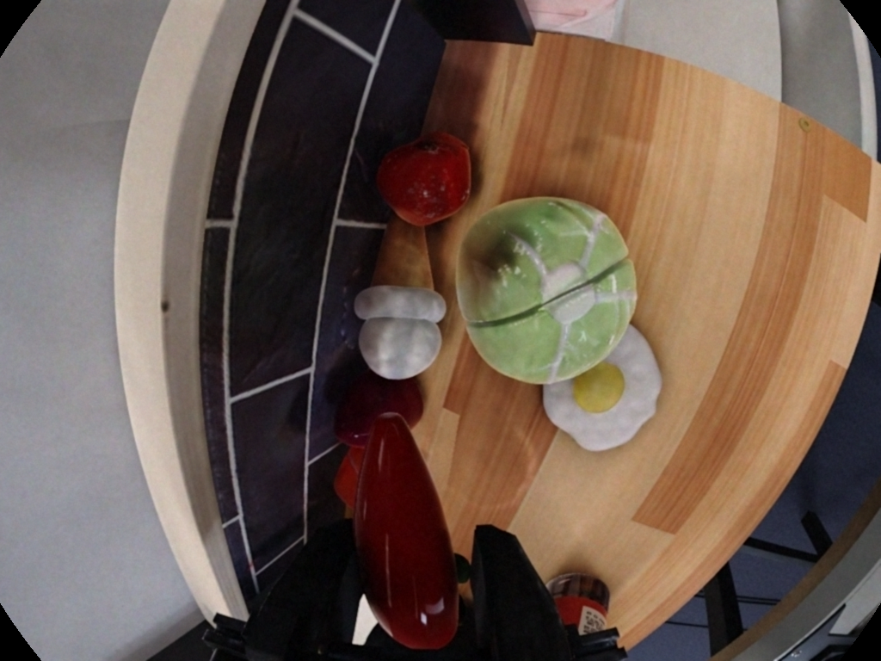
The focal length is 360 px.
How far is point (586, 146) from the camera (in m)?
0.13
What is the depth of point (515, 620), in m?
0.06
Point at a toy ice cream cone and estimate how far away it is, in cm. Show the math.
Pixel: (397, 281)
Endpoints: (357, 294), (439, 294)
Apparent span = 439 − 357 = 82 px
Real span ≈ 3.4 cm
Depth = focal length × real span / apparent span = 360 × 3.4 / 82 = 14.9 cm
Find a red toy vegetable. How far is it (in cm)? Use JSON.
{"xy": [422, 184], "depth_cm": 12.5}
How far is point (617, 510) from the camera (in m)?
0.15
